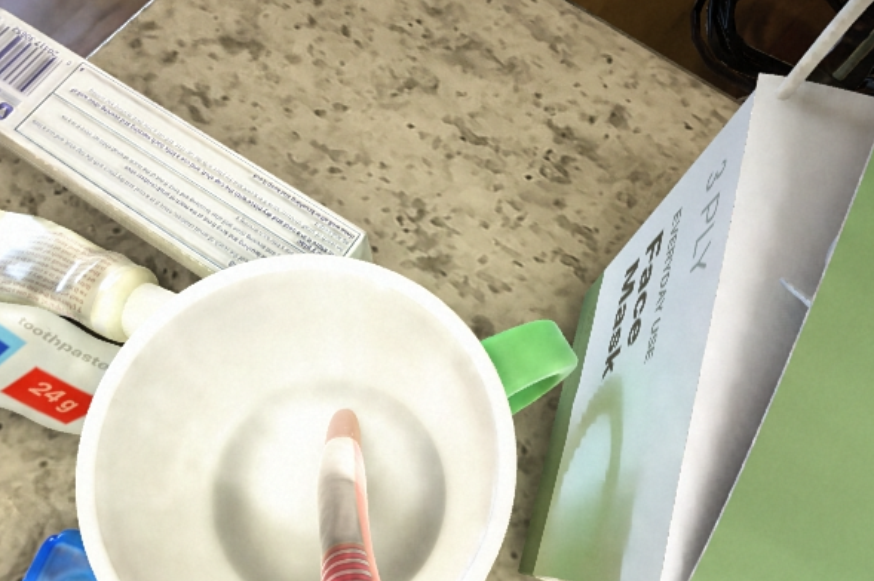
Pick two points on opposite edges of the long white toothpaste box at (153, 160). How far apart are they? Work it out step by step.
Actual size: about 3.8 cm
Opposite edges: (117, 221), (180, 118)
Size in the image = sqrt((180 - 117)^2 + (221 - 118)^2) = 121 px
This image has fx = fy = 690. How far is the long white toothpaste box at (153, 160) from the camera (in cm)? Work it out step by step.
Distance = focal length * actual size / size in the image = 690 * 3.8 / 121 = 21.7 cm
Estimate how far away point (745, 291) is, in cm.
10.6
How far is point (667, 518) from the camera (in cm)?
10.3
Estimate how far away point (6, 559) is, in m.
0.20
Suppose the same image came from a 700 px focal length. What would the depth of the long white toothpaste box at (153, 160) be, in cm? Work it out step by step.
Distance = focal length * actual size / size in the image = 700 * 3.8 / 121 = 22.0 cm
